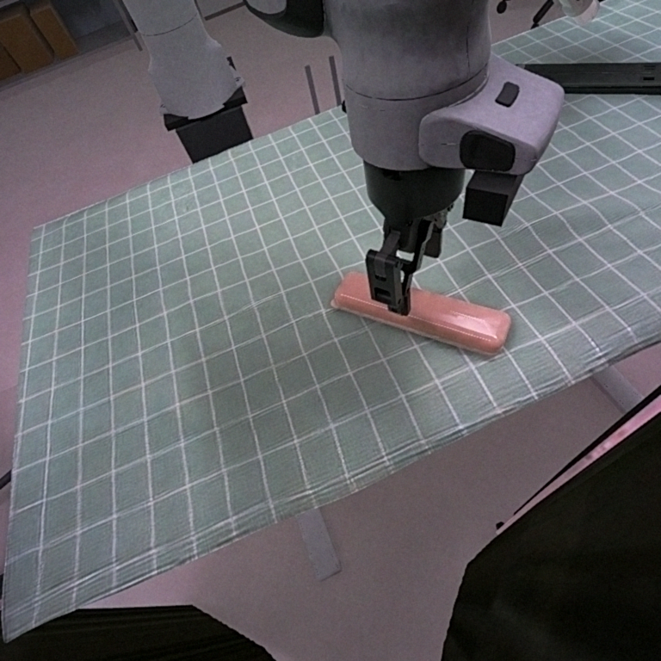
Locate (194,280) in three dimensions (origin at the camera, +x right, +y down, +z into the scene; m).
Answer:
(-0.189, -0.070, 0.562)

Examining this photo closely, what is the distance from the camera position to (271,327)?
0.493m

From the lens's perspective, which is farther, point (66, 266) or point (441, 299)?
point (66, 266)

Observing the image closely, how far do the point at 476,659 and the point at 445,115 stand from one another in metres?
0.494

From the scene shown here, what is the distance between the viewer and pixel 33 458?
0.456 meters

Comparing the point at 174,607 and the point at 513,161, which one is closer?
the point at 513,161

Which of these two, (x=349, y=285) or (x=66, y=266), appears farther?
(x=66, y=266)

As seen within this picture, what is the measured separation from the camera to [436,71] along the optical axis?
0.212m

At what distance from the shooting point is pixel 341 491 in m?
0.375

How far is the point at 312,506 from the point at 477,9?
0.373 metres

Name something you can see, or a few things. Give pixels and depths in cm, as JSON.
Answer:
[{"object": "pink long case", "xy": [355, 295], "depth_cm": 46.3}]

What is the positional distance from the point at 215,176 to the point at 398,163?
0.519 meters

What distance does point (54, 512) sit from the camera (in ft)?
1.361

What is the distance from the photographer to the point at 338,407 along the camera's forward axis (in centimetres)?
41.7

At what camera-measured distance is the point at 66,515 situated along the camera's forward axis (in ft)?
1.348

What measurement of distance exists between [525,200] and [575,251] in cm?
10.1

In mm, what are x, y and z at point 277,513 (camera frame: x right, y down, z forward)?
(-48, 167, 371)

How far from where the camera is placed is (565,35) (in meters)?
0.716
